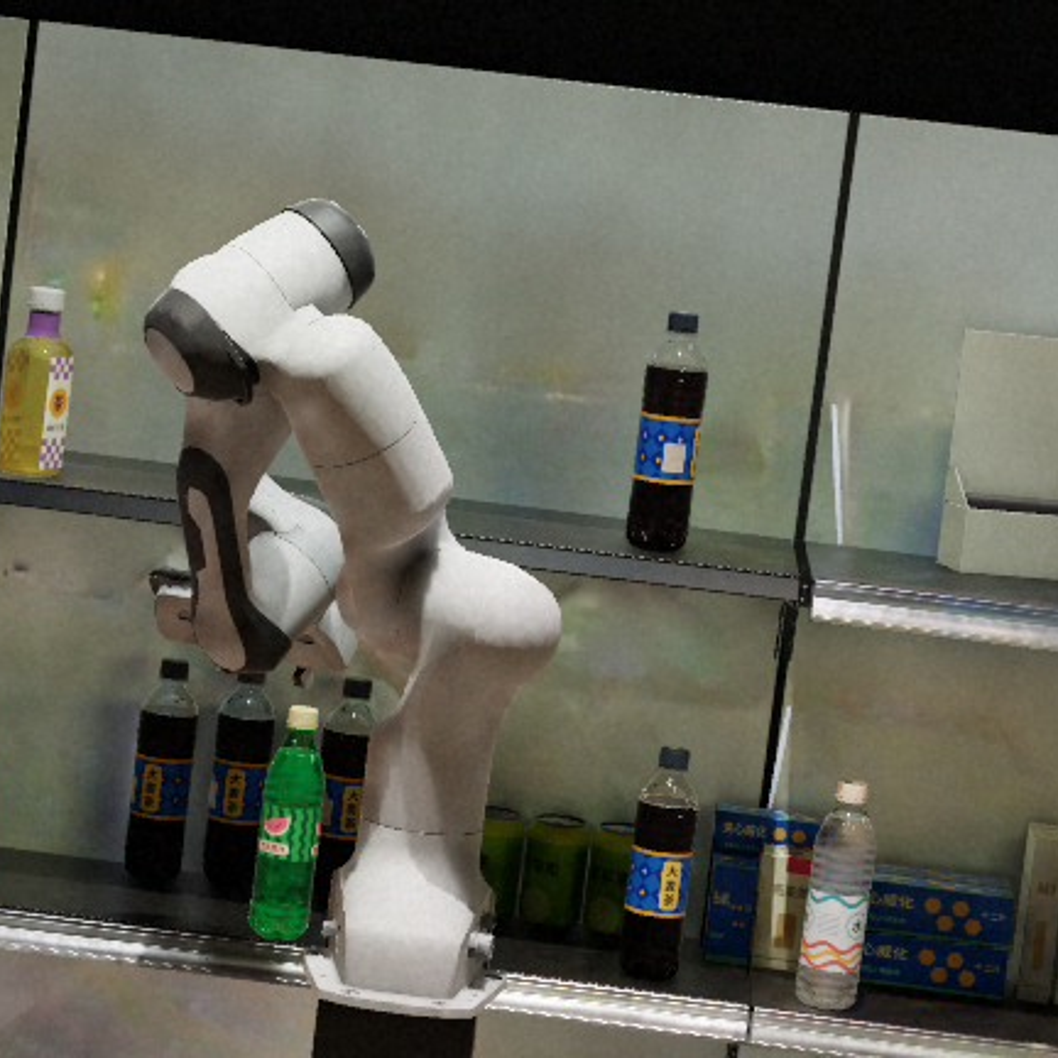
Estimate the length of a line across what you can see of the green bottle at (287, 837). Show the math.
True span ≈ 21.4 cm
Endpoints: (277, 937), (300, 729)
Span in the image = √((300 − 277)² + (937 − 729)²) = 209 px
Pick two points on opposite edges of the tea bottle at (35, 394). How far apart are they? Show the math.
True span ≈ 19.1 cm
Endpoints: (26, 477), (47, 289)
Span in the image = √((47 − 26)² + (477 − 289)²) = 189 px
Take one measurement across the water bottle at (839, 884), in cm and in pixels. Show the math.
True span ≈ 23.5 cm
Endpoints: (823, 1008), (854, 778)
Span in the image = √((854 − 823)² + (1008 − 778)²) = 232 px
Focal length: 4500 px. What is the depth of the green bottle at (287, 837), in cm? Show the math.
Distance from the camera = focal length × true span ÷ span in the image = 4500 × 21.4 ÷ 209 = 460.8 cm
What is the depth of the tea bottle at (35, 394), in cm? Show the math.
Distance from the camera = focal length × true span ÷ span in the image = 4500 × 19.1 ÷ 189 = 454.8 cm
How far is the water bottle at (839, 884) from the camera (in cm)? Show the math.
Distance from the camera = focal length × true span ÷ span in the image = 4500 × 23.5 ÷ 232 = 455.8 cm
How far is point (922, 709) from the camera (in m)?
4.75
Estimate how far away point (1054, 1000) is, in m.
4.68
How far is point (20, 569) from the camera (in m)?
4.84
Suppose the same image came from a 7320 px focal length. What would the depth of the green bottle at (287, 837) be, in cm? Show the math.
Distance from the camera = focal length × true span ÷ span in the image = 7320 × 21.4 ÷ 209 = 749.5 cm
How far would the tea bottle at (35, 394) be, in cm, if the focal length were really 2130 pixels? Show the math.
Distance from the camera = focal length × true span ÷ span in the image = 2130 × 19.1 ÷ 189 = 215.3 cm
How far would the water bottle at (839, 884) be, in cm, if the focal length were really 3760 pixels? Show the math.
Distance from the camera = focal length × true span ÷ span in the image = 3760 × 23.5 ÷ 232 = 380.9 cm
